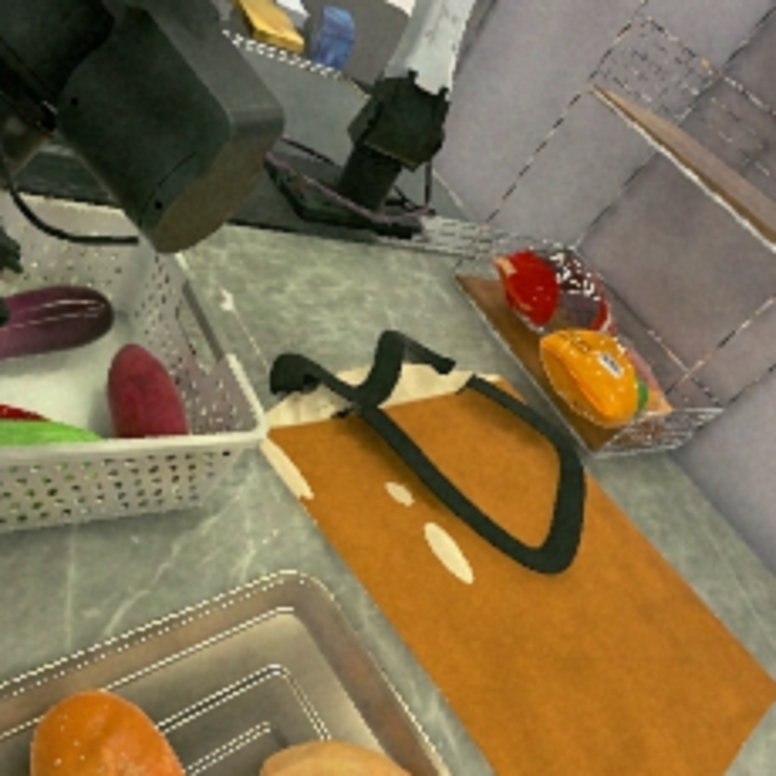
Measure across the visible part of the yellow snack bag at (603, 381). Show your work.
Real size ≈ 11.2 cm
Endpoints: (575, 330), (627, 424)
Size in the image = √((627 - 575)² + (424 - 330)²) = 107 px
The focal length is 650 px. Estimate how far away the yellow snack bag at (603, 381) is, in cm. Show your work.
Depth = focal length · real size / size in the image = 650 · 11.2 / 107 = 68.0 cm
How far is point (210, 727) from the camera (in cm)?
33.6
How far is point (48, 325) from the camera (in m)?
0.417
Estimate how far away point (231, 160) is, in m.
0.240
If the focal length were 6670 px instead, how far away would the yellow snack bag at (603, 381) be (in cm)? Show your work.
Depth = focal length · real size / size in the image = 6670 · 11.2 / 107 = 698.2 cm
